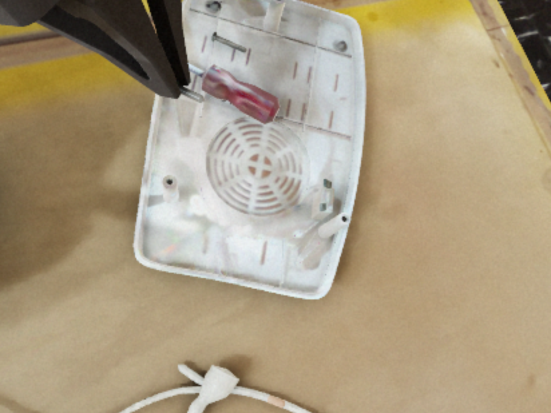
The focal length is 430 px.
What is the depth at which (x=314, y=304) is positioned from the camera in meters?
0.301

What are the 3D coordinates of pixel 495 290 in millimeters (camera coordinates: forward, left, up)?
(333, -177, -68)

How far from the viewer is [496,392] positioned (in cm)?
31.1

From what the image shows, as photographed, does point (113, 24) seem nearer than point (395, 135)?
Yes

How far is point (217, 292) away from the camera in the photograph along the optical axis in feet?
0.952

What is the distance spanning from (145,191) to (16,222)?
3.29 inches

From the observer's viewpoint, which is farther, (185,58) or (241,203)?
(241,203)

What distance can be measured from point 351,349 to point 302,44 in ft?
0.762

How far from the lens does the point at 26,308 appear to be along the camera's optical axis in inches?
10.45

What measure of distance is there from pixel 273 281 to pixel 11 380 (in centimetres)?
16.1

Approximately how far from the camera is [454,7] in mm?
405

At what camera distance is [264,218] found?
28.9 centimetres

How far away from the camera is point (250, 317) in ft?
0.952

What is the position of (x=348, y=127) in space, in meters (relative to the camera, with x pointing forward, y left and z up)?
(0.321, -0.056, 0.060)

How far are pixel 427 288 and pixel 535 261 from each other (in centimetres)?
10.8

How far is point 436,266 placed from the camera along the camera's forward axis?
12.93 inches

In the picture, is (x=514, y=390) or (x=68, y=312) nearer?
(x=68, y=312)
